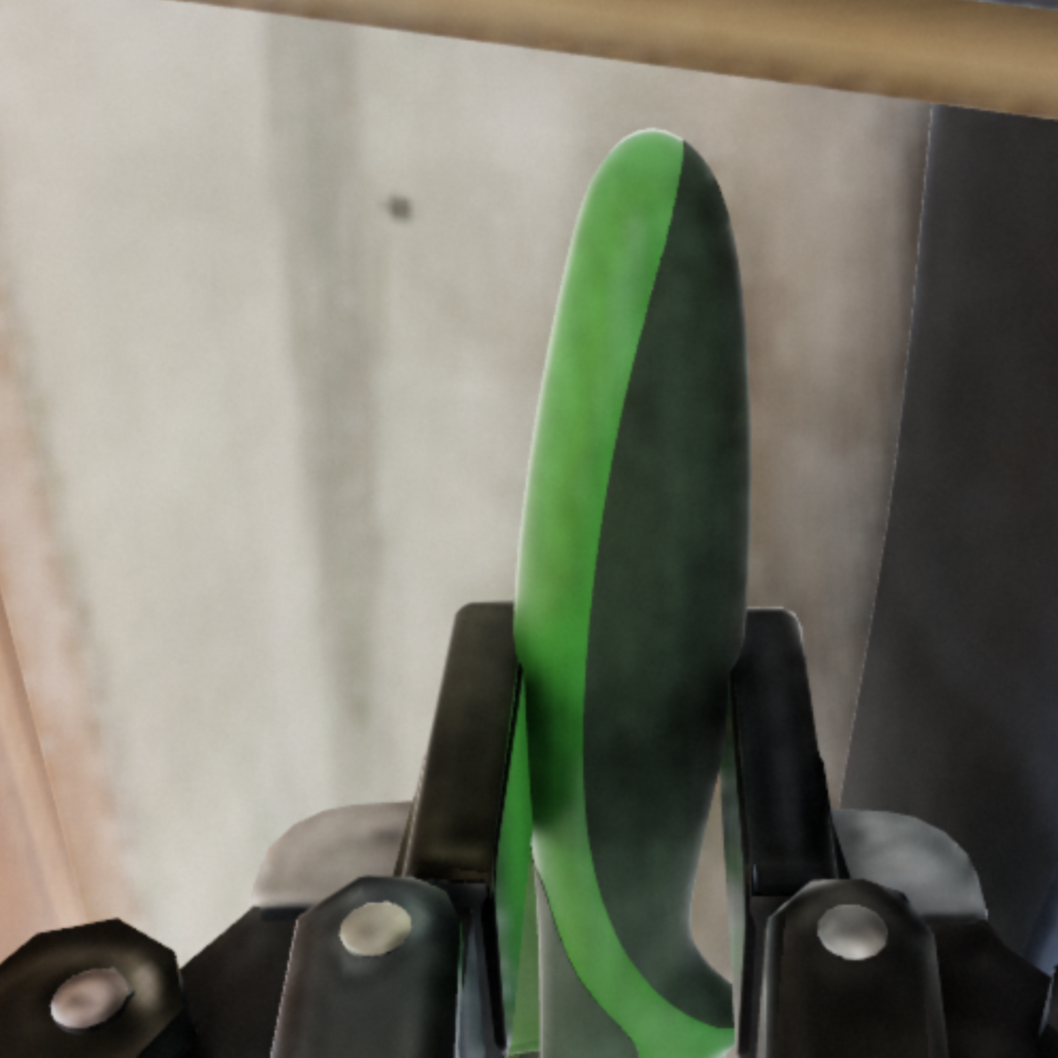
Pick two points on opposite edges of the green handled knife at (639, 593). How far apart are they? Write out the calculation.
Actual size ≈ 2.0 cm
Edges: (515, 590), (746, 597)
Size in pixels = √((746 − 515)² + (597 − 590)²) = 231 px
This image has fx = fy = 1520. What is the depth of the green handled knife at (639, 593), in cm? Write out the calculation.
Depth = focal length × actual size ÷ size in pixels = 1520 × 2.0 ÷ 231 = 13.2 cm
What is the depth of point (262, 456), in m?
0.155
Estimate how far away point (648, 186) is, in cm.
10.9
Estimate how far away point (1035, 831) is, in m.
0.129
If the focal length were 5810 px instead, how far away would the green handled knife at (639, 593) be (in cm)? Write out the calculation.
Depth = focal length × actual size ÷ size in pixels = 5810 × 2.0 ÷ 231 = 50.3 cm
